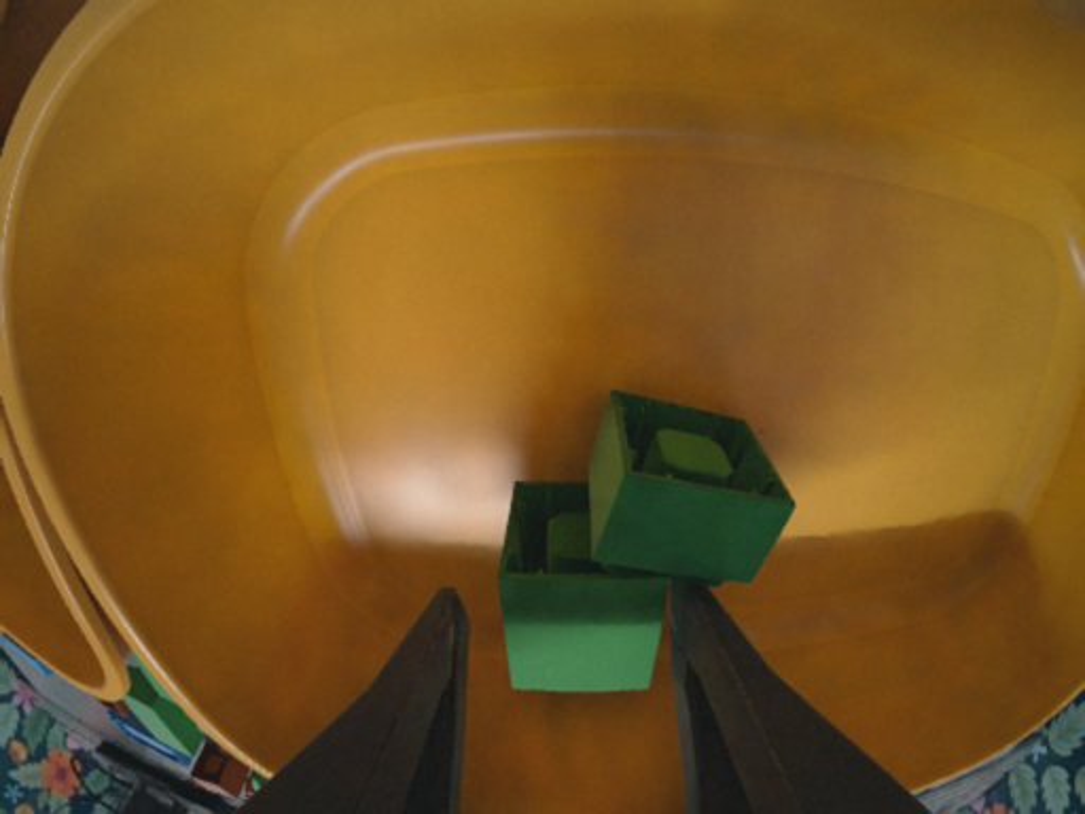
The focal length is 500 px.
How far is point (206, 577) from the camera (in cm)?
8.2
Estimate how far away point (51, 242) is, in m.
0.039
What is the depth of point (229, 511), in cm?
9.1
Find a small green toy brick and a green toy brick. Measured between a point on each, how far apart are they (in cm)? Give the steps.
Small green toy brick: pixel (641, 494), depth ≈ 7.7 cm
Green toy brick: pixel (594, 624), depth ≈ 9.1 cm
Difference in the image plane ≈ 2.9 cm
Depth difference = 9.1 − 7.7 = 1.4 cm
Straight-line distance = √(difference in the image plane² + depth difference²) = √(2.9² + 1.4²) = 3.2 cm
